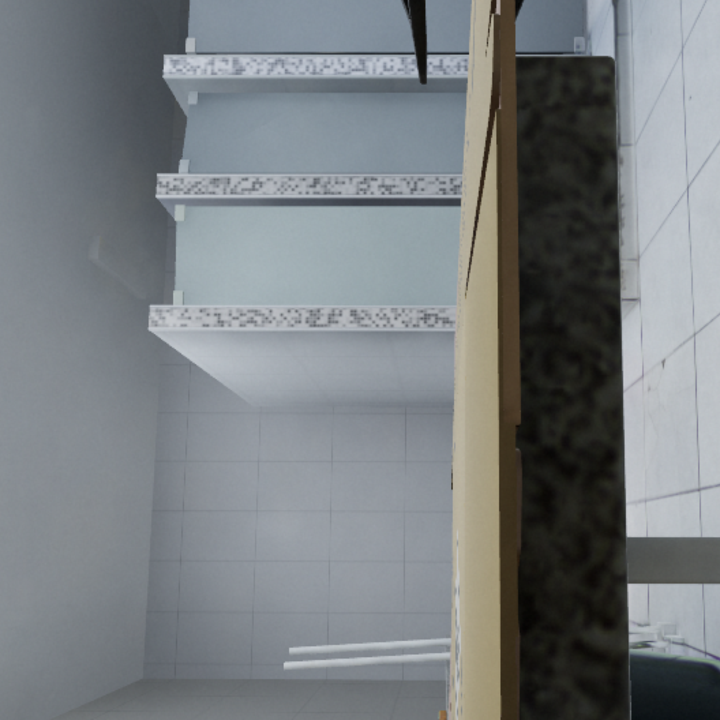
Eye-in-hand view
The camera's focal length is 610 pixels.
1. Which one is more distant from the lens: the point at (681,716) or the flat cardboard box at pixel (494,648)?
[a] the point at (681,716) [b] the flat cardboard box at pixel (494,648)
a
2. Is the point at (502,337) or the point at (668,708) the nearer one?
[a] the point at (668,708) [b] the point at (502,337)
b
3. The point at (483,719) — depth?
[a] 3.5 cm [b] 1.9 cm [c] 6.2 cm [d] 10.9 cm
d
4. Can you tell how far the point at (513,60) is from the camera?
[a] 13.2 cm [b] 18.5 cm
a
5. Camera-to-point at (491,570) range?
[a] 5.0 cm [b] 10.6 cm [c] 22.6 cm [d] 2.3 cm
b
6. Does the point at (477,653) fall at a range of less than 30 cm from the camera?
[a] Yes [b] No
a
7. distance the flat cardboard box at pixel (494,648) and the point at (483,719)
2.5 cm
